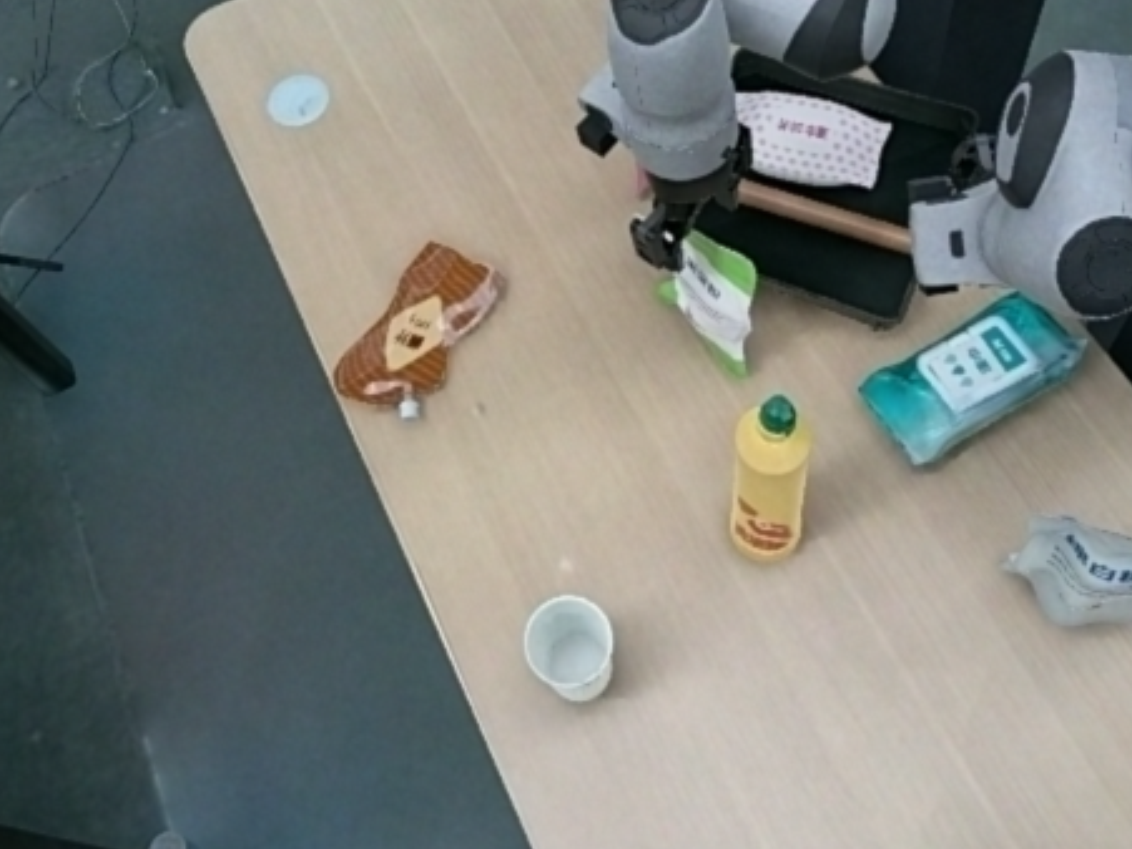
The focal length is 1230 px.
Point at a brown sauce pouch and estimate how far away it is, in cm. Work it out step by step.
Position in the image: (395, 370)
Edges: (366, 402), (471, 259)
Span in pixels = √((471 − 366)² + (402 − 259)²) = 177 px
Actual span ≈ 18.4 cm
Depth = focal length × actual span / span in pixels = 1230 × 18.4 / 177 = 127.9 cm
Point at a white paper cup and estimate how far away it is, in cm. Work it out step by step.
Position in the image: (581, 654)
Edges: (568, 595), (568, 697)
Span in pixels = 697 − 595 = 102 px
Actual span ≈ 8.7 cm
Depth = focal length × actual span / span in pixels = 1230 × 8.7 / 102 = 104.9 cm
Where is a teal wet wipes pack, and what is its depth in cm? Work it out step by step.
Position in the image: (957, 398)
Edges: (886, 427), (1058, 321)
Span in pixels = √((1058 − 886)² + (427 − 321)²) = 202 px
Actual span ≈ 20.4 cm
Depth = focal length × actual span / span in pixels = 1230 × 20.4 / 202 = 124.2 cm
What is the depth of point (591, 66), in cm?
145.6
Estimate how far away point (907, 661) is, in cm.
108.5
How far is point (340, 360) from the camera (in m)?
1.292
